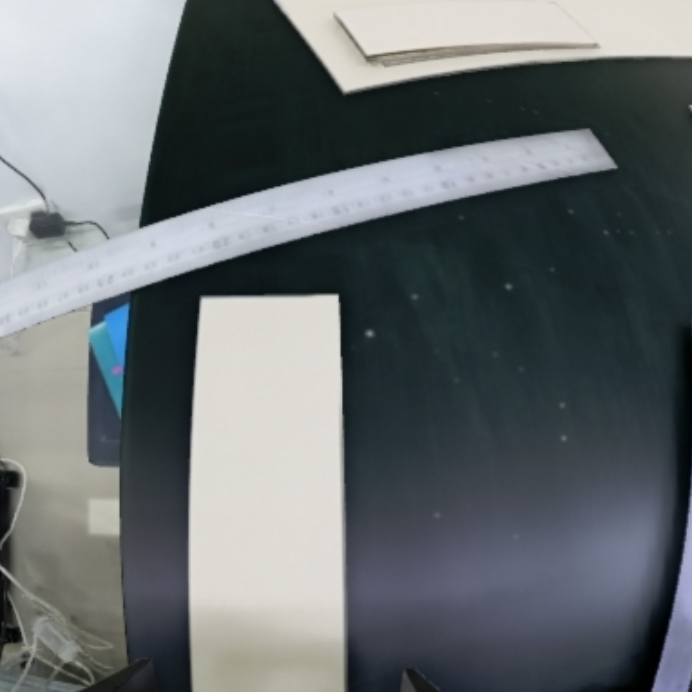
How far left or right of the fingertips is the spot at (201, 404)? Report lengths in mm. Tell me briefly.
Answer:
Maybe 28 millimeters left.
What's the horizontal offset of the ruler at pixel (125, 263) from the tool tip in this view? Report lengths in mm. Tell me briefly.
Answer:
My estimate is 66 millimeters left.
Before grasping, in my camera's picture, do I need to go up or down to point straight at the spot at (201, 404)? Tell me briefly.
Answer:
The gripper should go up.
how much to move the arm left or right and up or down so it lines up with the spot at (354, 218)
Report lengths in mm. Tell me briefly.
Answer:
26 millimeters right and 142 millimeters up in the gripper's frame.
Along the viewing direction, how far away is the ruler at pixel (125, 263)? Report lengths in mm. Tell me briefly.
Answer:
Approximately 183 millimeters.
How far is it, along the gripper's heading, from the fingertips to the spot at (201, 404)? Report lengths in mm. Tell me briefly.
Answer:
53 millimeters more.
